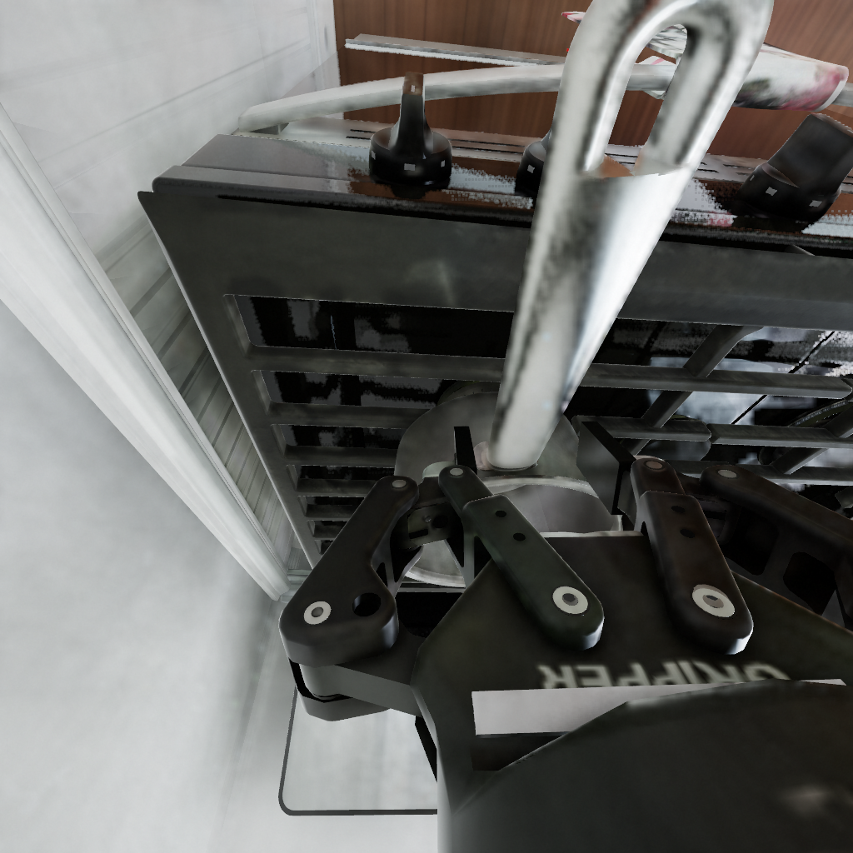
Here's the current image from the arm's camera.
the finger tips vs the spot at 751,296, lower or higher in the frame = lower
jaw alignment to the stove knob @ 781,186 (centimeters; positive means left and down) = -17.3, -11.9
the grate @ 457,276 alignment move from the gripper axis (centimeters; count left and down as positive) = 3.0, -6.8
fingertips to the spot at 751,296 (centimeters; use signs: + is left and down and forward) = -11.8, -5.9, 4.8
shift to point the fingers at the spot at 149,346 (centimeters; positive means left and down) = 26.9, -1.5
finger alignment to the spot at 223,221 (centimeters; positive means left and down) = 13.2, -9.1
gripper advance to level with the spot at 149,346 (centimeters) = 13.7
